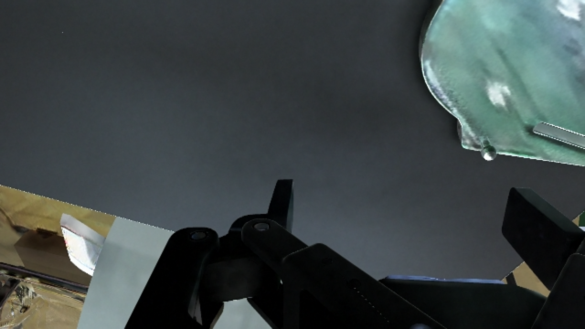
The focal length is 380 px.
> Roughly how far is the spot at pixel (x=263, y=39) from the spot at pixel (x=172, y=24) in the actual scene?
It's about 7.6 centimetres.
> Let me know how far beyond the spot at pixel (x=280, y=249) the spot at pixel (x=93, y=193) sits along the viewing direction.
Approximately 36.5 centimetres.
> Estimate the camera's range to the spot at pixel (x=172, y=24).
It's roughly 31.0 centimetres from the lens.
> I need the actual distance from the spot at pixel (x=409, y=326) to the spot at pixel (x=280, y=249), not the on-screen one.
Straight line: 4.1 centimetres.
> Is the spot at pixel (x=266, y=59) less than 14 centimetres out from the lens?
No.
